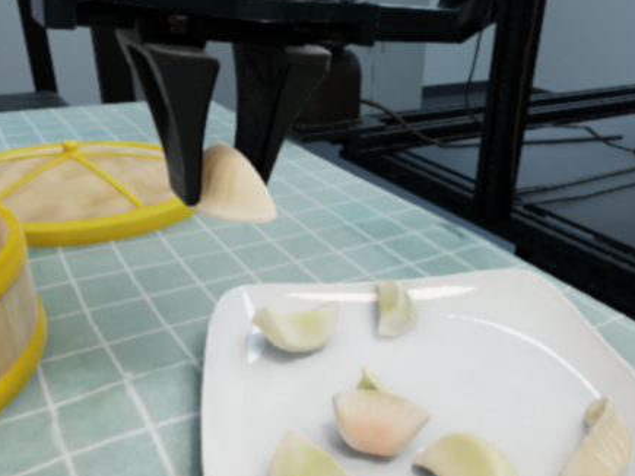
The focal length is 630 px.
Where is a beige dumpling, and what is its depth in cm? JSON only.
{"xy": [226, 197], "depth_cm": 27.9}
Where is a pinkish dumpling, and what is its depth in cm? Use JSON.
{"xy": [381, 431], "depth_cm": 29.4}
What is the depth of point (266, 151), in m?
0.28
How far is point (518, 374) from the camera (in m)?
0.37
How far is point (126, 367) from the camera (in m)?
0.37
